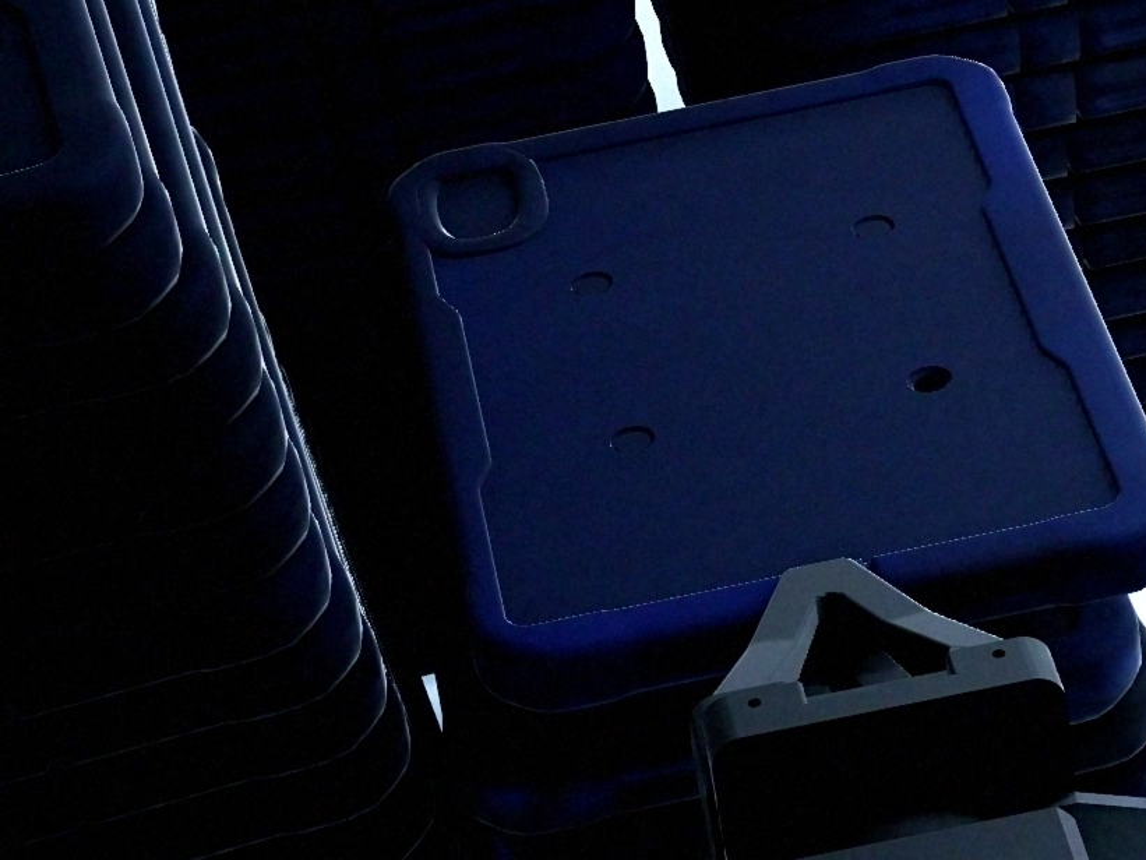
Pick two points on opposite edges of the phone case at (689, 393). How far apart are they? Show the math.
Physical size ≈ 14.6 cm
Endpoints: (434, 445), (1099, 312)
Size in pixels = √((1099 - 434)² + (445 - 312)²) = 678 px
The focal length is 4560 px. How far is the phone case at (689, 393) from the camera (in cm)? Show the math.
Depth = focal length · physical size / size in pixels = 4560 · 14.6 / 678 = 98.2 cm
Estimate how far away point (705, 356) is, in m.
0.993
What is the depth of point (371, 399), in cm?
109.0
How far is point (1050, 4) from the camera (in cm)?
110.7
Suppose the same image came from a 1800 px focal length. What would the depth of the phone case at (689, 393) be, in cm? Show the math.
Depth = focal length · physical size / size in pixels = 1800 · 14.6 / 678 = 38.8 cm
